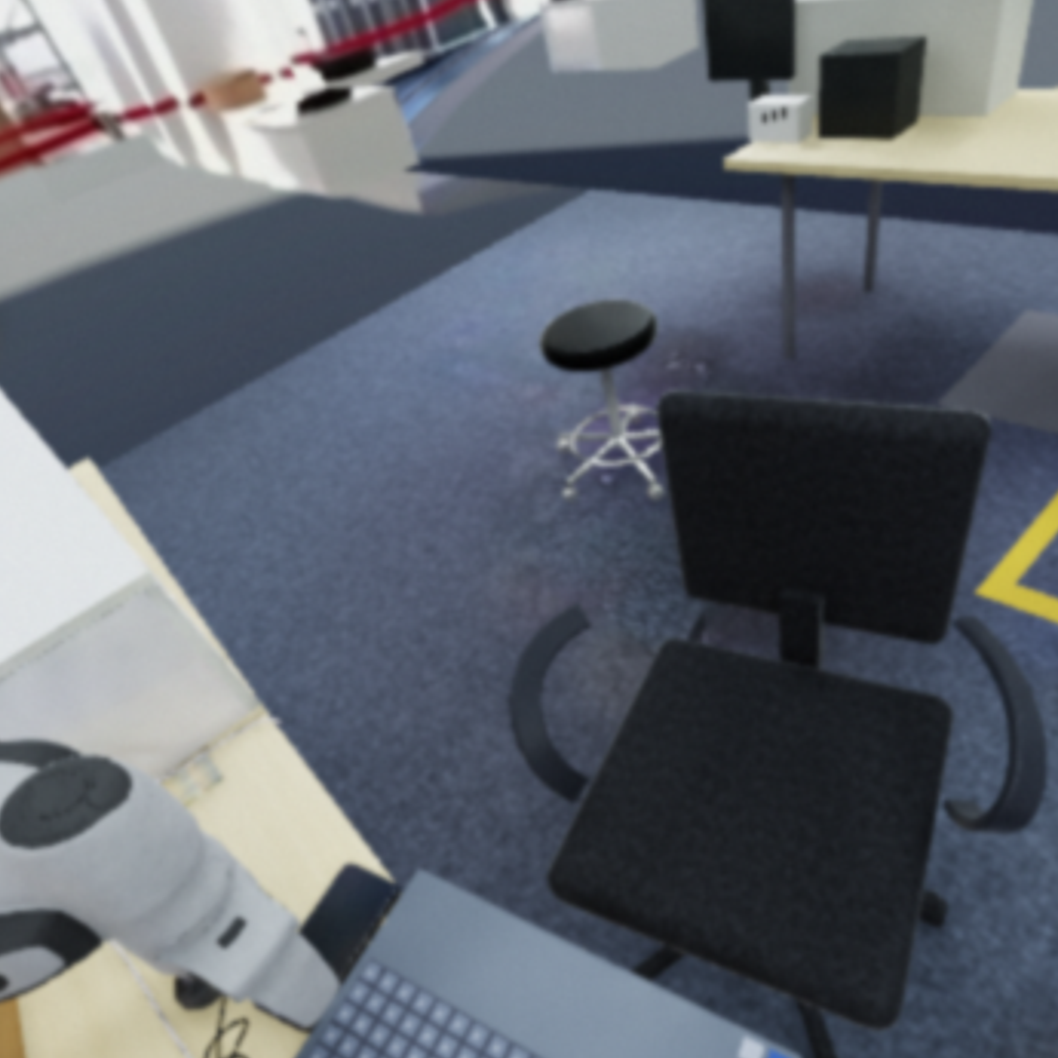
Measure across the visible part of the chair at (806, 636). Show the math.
Actual size ≈ 69.3 cm
Edge pixels: (728, 971), (861, 402)
Size in the image = √((861 - 728)² + (971 - 402)²) = 584 px
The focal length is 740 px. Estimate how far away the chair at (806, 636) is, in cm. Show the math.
Distance = focal length · actual size / size in the image = 740 · 69.3 / 584 = 87.8 cm
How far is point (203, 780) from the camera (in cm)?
86.8
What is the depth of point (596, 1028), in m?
0.595
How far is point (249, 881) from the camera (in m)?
0.557
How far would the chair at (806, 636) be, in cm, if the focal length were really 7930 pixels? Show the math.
Distance = focal length · actual size / size in the image = 7930 · 69.3 / 584 = 941.0 cm
